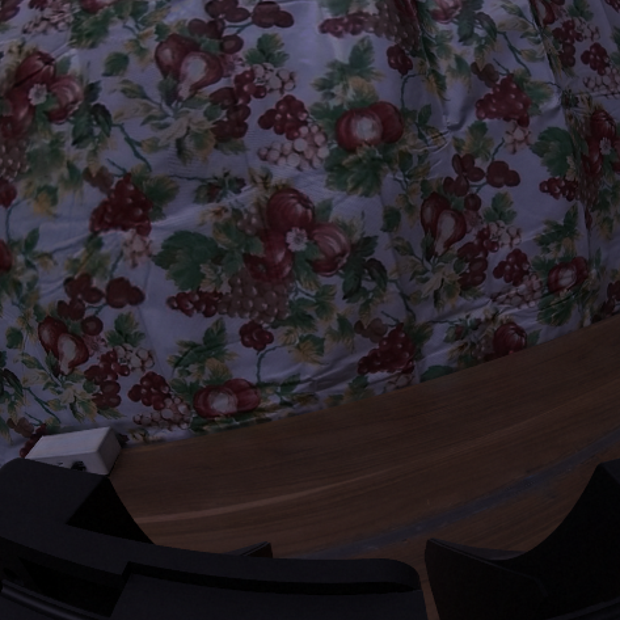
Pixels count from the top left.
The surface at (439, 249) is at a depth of 57.7 cm.
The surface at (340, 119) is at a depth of 48.9 cm.
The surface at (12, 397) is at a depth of 54.7 cm.
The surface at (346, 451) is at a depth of 49.2 cm.
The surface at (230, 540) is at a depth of 37.9 cm.
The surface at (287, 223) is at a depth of 53.7 cm.
